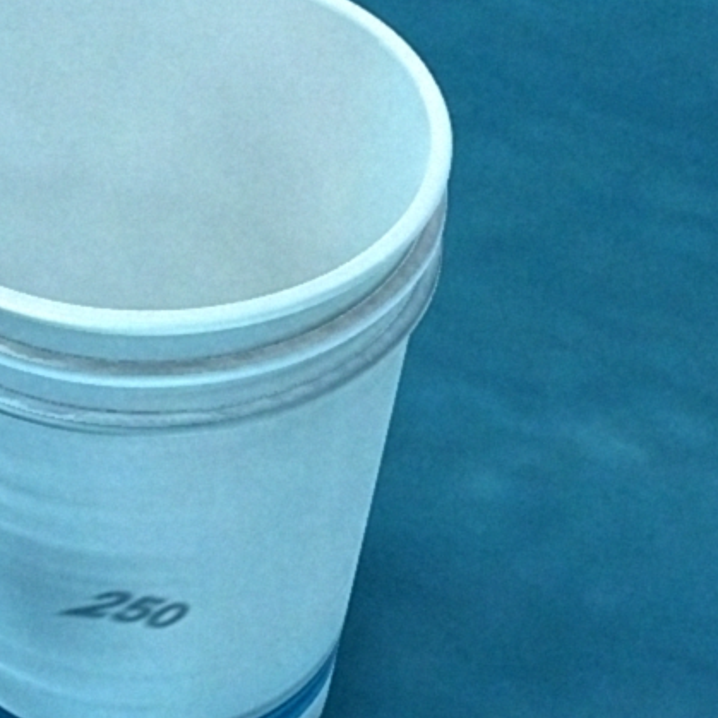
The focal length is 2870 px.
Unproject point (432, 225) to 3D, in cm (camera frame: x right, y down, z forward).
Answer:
(0.9, -1.6, 34.0)

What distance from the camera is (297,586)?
0.361 m

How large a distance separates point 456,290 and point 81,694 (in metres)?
0.127

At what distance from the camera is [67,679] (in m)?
0.364

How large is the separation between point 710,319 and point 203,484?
0.503 ft

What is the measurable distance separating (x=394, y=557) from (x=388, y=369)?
8.2 centimetres

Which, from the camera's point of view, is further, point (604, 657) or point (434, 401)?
point (434, 401)

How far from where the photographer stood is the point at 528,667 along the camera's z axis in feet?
1.341

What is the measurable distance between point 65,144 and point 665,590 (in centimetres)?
11.3

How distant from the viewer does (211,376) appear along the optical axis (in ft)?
1.050

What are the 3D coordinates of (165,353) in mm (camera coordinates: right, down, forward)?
(-21, -1, 320)

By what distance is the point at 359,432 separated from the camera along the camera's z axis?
0.348 metres

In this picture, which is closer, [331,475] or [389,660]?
[331,475]

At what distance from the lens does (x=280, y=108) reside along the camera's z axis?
37.3cm

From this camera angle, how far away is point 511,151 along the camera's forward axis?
19.57 inches

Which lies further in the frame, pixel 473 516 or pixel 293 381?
pixel 473 516

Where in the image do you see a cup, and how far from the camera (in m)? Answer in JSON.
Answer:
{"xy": [151, 379], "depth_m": 0.319}

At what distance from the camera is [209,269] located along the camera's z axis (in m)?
0.392
